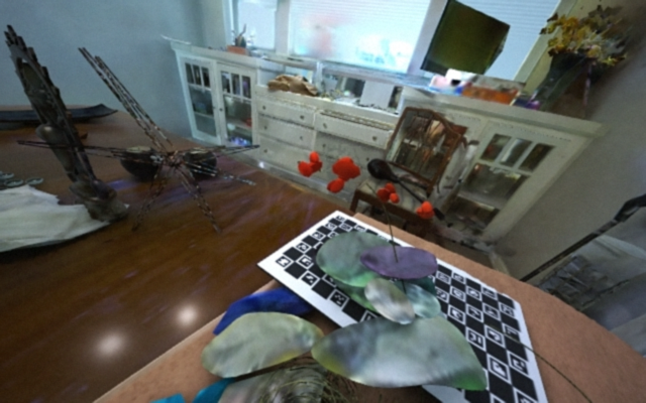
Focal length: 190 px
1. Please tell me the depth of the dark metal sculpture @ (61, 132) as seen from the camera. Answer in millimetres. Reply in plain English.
Maybe 221 mm.
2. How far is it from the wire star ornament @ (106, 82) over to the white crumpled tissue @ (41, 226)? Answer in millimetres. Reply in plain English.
My estimate is 221 mm.
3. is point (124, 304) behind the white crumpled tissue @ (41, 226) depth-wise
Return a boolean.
false
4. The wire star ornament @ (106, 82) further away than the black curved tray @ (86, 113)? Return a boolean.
false
